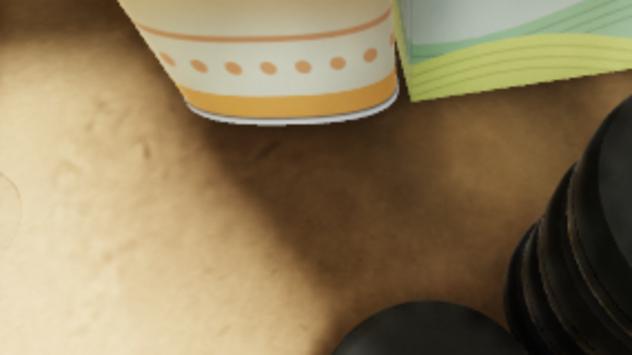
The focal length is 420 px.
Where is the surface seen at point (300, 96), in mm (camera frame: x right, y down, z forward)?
(-2, -32, 199)

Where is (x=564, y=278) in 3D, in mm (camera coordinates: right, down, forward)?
(63, 25, 91)

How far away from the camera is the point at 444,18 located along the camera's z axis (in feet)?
0.561

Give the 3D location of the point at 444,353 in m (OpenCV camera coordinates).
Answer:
(0.042, 0.057, 0.121)

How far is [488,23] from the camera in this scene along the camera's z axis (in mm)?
172

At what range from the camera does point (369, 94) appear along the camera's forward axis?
19.9 cm

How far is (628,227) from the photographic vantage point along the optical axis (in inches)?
2.82

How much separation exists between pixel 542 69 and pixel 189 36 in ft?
0.494

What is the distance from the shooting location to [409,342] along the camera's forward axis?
0.413 feet

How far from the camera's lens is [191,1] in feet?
0.556

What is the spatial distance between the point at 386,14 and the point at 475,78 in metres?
0.054

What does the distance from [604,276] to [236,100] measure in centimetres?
16.9

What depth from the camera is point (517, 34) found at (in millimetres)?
177

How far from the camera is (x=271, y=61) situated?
0.185m

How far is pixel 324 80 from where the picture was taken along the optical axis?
19.1 cm

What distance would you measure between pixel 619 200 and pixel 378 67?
12.8 centimetres
